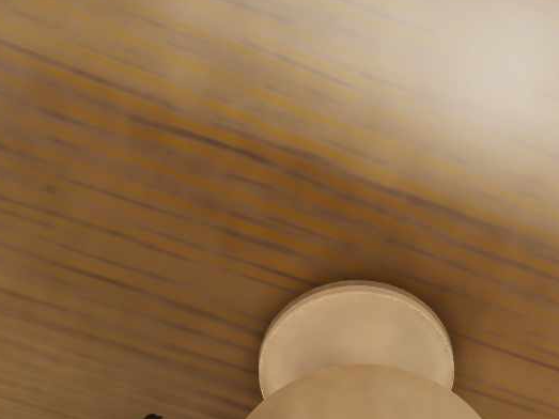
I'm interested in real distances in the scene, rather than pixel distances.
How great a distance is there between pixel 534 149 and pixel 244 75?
56mm

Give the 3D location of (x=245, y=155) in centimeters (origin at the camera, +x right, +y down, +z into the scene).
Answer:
(-0.6, -1.0, 13.5)

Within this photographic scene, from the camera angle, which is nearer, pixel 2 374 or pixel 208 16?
pixel 208 16

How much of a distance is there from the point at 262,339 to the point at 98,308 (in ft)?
0.11

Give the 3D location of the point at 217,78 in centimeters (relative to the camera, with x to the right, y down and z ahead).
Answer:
(-1.1, -2.4, 12.9)

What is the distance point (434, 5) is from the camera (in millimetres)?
122

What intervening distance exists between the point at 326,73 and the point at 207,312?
0.184ft

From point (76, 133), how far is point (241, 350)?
5.6 cm

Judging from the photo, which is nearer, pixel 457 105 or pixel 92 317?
pixel 457 105

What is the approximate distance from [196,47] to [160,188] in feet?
0.09

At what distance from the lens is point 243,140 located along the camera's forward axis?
0.13 meters

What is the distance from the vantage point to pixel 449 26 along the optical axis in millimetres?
123

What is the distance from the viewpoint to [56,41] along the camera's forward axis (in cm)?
12.9

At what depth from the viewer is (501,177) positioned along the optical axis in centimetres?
13.3

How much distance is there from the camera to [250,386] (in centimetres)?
15.5

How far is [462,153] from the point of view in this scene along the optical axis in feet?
0.43

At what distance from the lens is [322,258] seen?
0.465 ft

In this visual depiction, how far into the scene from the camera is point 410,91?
128 mm

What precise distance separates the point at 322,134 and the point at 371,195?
0.02m

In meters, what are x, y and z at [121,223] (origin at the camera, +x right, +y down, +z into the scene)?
(-0.031, 0.003, 0.142)

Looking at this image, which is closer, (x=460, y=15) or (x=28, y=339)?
(x=460, y=15)
